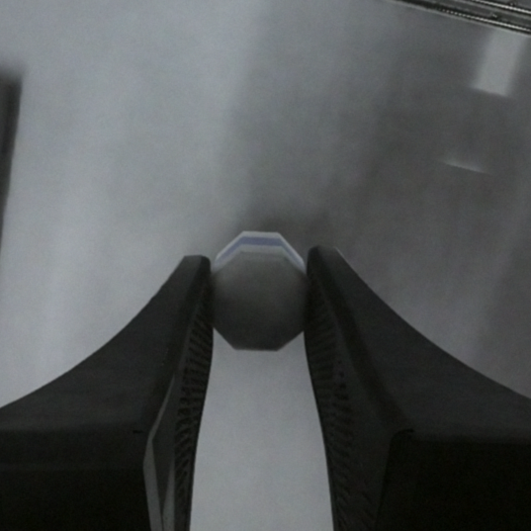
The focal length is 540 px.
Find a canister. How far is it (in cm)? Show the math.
Pixel: (247, 300)
Edge pixels: (208, 289), (310, 294)
Apparent size = √((310 − 208)² + (294 − 289)²) = 102 px
Actual size ≈ 2.2 cm
Distance = focal length × actual size ÷ apparent size = 540 × 2.2 ÷ 102 = 11.6 cm
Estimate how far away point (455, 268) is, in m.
0.165
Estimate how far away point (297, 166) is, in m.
0.162
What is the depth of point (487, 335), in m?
0.168
